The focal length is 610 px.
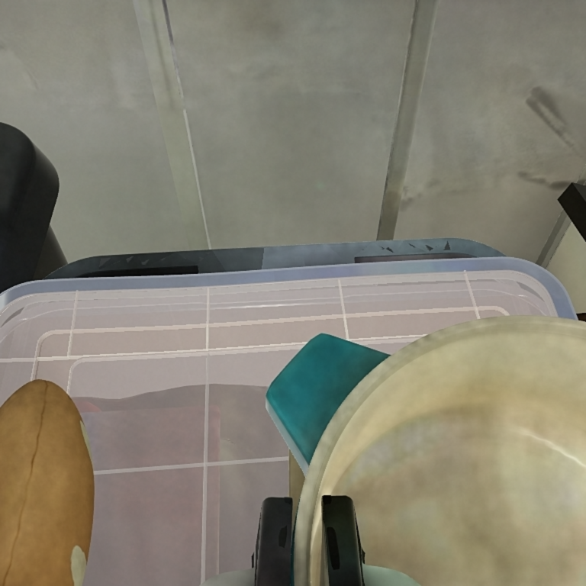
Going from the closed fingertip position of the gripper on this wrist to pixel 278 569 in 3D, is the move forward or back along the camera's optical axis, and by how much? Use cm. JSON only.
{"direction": "back", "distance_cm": 3.2}

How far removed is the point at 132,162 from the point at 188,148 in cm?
12.4

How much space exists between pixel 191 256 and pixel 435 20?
2.535 feet

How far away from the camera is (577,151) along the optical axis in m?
1.326

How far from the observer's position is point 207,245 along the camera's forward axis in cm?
148.8

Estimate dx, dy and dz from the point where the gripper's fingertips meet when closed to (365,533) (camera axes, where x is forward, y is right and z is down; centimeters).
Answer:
(3.5, 1.9, 1.4)

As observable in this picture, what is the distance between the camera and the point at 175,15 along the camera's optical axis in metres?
1.012

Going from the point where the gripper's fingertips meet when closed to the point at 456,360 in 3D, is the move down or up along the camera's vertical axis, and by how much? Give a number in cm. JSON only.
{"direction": "up", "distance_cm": 4.0}

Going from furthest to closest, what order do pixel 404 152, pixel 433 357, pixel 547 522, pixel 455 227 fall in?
pixel 455 227 > pixel 404 152 > pixel 547 522 > pixel 433 357

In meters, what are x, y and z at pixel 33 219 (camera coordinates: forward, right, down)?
(0.523, -0.223, -0.063)

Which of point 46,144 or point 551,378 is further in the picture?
point 46,144

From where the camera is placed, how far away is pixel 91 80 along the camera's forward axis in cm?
109.9

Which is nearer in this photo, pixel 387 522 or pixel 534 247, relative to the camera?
pixel 387 522

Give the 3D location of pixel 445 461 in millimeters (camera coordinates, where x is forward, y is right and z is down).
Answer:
(199, 50, 55)

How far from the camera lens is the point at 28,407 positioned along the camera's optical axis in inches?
11.36

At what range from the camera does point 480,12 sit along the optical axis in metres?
1.046

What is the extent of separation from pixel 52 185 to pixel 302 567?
51.1 centimetres

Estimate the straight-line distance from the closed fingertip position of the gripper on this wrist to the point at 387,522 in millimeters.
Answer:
47

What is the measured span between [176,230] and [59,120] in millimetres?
370

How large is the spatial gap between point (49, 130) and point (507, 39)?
34.27 inches

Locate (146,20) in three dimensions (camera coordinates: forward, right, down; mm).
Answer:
(1013, -244, -452)

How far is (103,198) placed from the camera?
1337 millimetres

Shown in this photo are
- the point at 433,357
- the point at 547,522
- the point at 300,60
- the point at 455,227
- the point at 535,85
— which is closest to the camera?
the point at 433,357

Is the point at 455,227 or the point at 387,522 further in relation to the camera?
the point at 455,227

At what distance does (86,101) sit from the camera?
3.722ft

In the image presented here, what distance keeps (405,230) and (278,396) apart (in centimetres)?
138.4

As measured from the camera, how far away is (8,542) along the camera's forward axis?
0.252 meters
